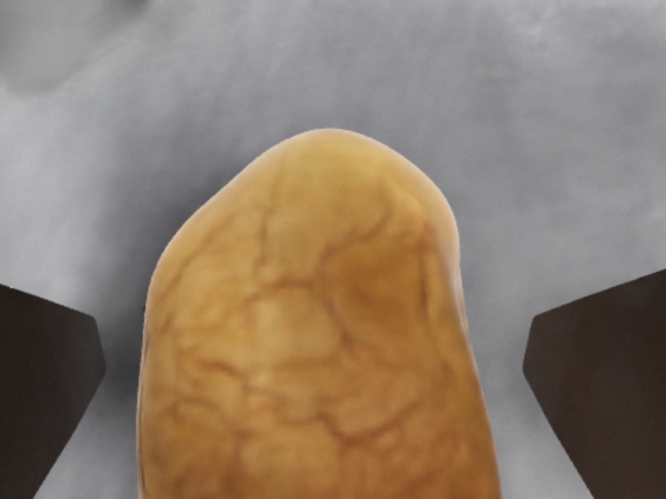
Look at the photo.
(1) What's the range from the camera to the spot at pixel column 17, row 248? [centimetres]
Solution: About 12.2 cm from the camera.
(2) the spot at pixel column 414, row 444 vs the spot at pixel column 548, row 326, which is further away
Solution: The spot at pixel column 548, row 326 sits farther back.
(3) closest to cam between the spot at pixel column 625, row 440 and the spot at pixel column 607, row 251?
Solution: The spot at pixel column 625, row 440, by the look of it.
